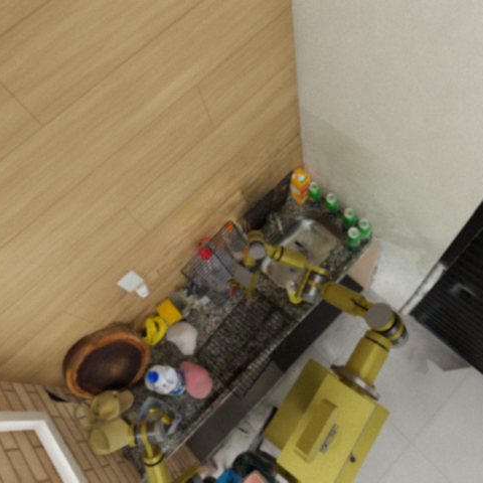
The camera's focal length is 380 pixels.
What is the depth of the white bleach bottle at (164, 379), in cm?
157.4
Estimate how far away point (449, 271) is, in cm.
172.3
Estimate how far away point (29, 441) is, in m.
1.225
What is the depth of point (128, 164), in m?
1.126
